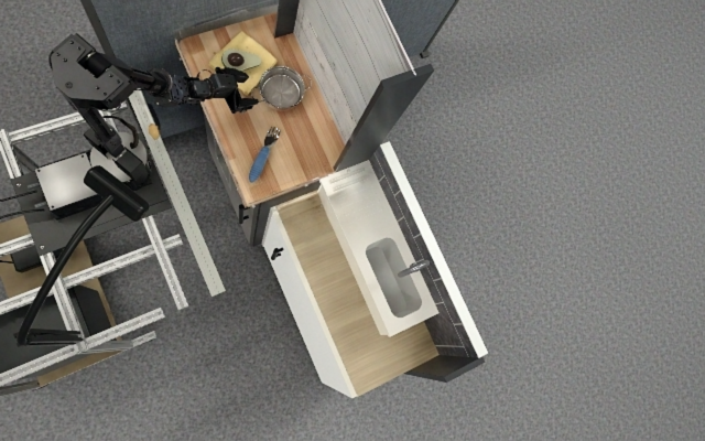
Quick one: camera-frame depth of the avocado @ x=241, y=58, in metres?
1.14
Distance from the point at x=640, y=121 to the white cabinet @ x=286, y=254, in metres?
1.61
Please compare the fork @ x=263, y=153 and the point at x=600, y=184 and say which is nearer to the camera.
fork @ x=263, y=153
